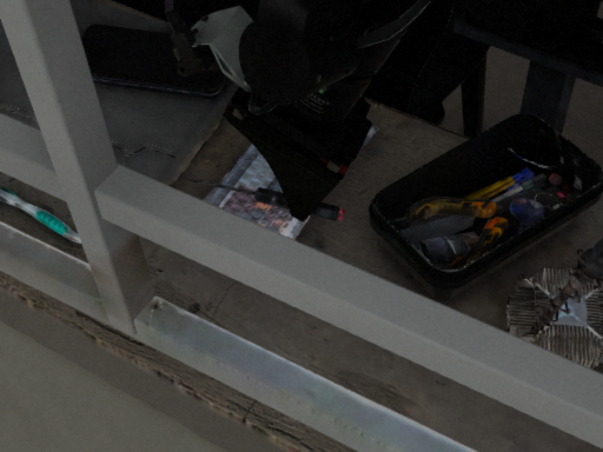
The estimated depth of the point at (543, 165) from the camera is 92.4cm.
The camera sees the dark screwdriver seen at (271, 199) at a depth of 82.3cm.
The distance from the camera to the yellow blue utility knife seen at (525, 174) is 93.7cm.
